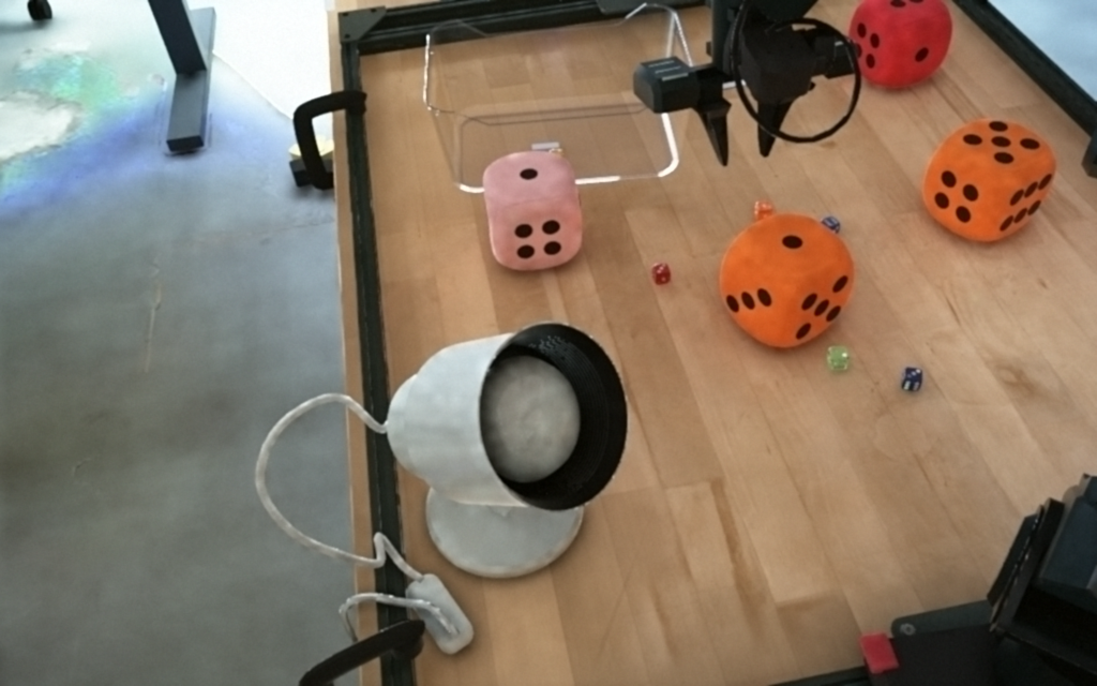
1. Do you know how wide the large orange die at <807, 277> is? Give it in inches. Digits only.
4.1
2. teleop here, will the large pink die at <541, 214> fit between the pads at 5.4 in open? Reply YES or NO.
YES
